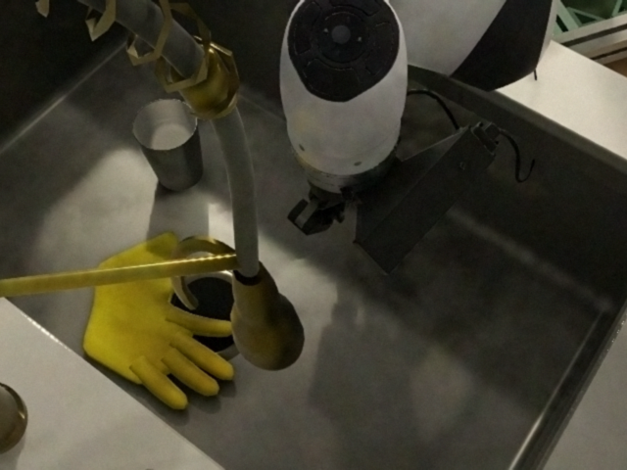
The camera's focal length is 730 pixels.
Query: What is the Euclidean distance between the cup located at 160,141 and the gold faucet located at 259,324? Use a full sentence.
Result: The distance separating the cup located at 160,141 and the gold faucet located at 259,324 is roughly 50.3 centimeters.
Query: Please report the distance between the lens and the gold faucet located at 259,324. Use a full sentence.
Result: From the viewpoint of this photo, the gold faucet located at 259,324 is 39.2 centimeters away.
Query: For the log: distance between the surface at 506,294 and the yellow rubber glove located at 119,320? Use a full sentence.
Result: Going straight from the surface at 506,294 to the yellow rubber glove located at 119,320 covers 41.4 centimeters.
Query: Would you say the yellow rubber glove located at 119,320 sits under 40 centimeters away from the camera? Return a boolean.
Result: false
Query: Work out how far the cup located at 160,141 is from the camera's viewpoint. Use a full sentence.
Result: The estimated depth of the cup located at 160,141 from the camera is 84.7 centimeters.
